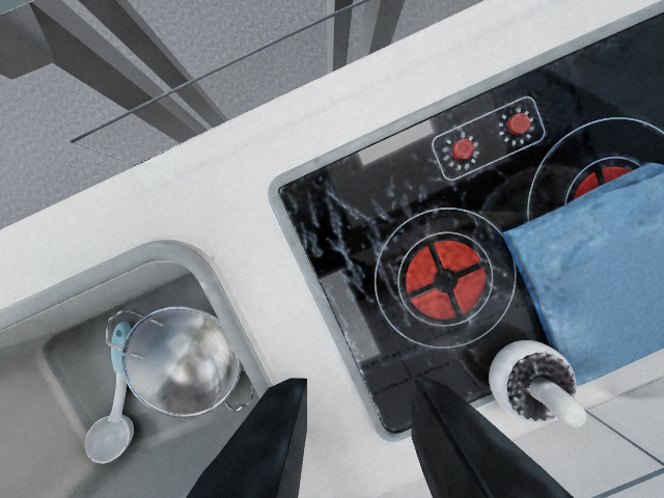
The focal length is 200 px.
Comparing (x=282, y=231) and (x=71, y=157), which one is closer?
(x=282, y=231)

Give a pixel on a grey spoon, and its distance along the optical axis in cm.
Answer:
(120,429), 20.1 cm

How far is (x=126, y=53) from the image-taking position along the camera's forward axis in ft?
2.365

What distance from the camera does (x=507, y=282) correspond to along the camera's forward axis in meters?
0.131

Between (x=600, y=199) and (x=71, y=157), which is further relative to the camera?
(x=71, y=157)

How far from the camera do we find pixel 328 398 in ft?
0.458

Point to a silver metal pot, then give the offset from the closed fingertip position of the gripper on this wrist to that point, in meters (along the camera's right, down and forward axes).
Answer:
(158, 353), offset (-0.172, 0.043, 0.118)

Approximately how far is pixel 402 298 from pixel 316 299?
56 mm

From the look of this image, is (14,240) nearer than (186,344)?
Yes

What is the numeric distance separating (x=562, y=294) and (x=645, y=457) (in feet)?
0.313

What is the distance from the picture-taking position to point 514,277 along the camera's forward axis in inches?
5.16

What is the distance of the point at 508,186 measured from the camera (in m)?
0.127

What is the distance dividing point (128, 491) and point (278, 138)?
301 millimetres

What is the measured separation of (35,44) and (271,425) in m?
0.304

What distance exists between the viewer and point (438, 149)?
0.125 metres

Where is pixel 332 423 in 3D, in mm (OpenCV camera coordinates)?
(0, 123, 141)

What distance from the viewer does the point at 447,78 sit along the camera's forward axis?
0.126m

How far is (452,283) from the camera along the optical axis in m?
0.131

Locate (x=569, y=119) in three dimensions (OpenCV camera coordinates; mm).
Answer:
(148, -80, 125)
